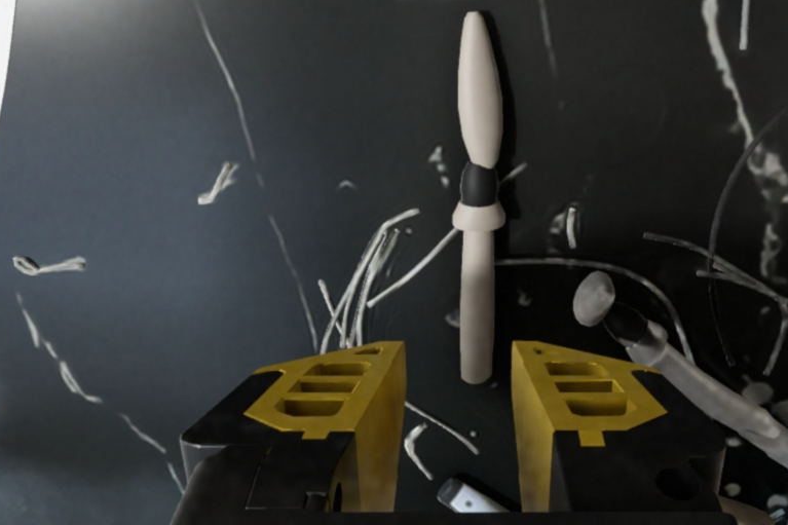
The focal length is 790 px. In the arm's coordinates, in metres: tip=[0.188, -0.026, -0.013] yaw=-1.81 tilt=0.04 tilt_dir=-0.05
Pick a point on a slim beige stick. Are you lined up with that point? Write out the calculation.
Slim beige stick: at (480, 184)
Where the gripper would land: (460, 292)
Offset right in the picture ~ 0.005 m
Offset up in the picture ~ 0.035 m
Picture right, in the arm's axes = (cos(yaw), sin(yaw)) = (cos(-1.81), sin(-1.81)) = (-0.237, -0.972)
Picture up, in the arm's axes = (-sin(yaw), cos(yaw)) = (0.972, -0.237)
Move = offset right * picture right + offset up * picture up = 0.005 * (-0.237, -0.972) + 0.035 * (0.972, -0.237) = (0.033, -0.013) m
New position = tip + move = (0.188, -0.026) + (0.033, -0.013) = (0.221, -0.039) m
Distance to move = sqrt(0.033**2 + (-0.013)**2) = 0.035 m
Lined up (within 0.02 m)? 0.035 >= 0.02, so no
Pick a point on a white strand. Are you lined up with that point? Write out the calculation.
White strand: at (371, 249)
Where the gripper would land: (460, 292)
Offset right in the picture ~ -0.023 m
Offset up in the picture ~ 0.014 m
Picture right, in the arm's axes = (cos(yaw), sin(yaw)) = (cos(-1.81), sin(-1.81)) = (-0.237, -0.972)
Picture up, in the arm's axes = (-sin(yaw), cos(yaw)) = (0.972, -0.237)
Move = offset right * picture right + offset up * picture up = -0.023 * (-0.237, -0.972) + 0.014 * (0.972, -0.237) = (0.019, 0.019) m
New position = tip + move = (0.188, -0.026) + (0.019, 0.019) = (0.207, -0.007) m
Distance to move = sqrt(0.019**2 + 0.019**2) = 0.027 m
Lined up (within 0.02 m)? 0.027 >= 0.02, so no
